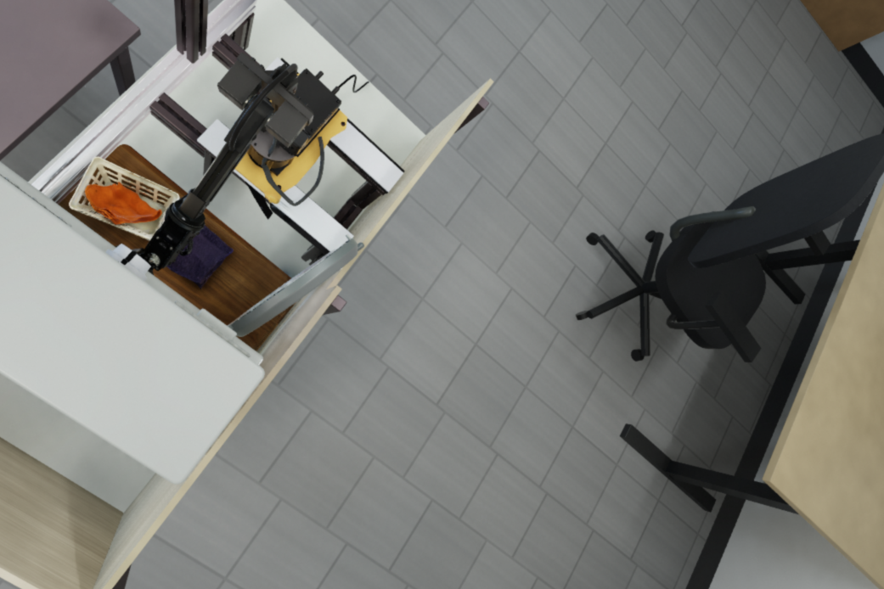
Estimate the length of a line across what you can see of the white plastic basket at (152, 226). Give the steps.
True span ≈ 10.1 cm
Edge pixels: (112, 225), (136, 173)
Apparent span = sqrt((136 - 112)^2 + (225 - 173)^2) = 57 px
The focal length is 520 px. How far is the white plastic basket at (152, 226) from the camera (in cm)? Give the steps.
Distance = focal length * true span / apparent span = 520 * 10.1 / 57 = 92.1 cm
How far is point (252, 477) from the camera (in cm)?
182.6
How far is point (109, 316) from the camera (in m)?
0.517
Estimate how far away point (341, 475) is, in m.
1.939
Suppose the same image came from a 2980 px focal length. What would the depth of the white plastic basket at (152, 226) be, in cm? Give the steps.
Distance = focal length * true span / apparent span = 2980 * 10.1 / 57 = 528.0 cm
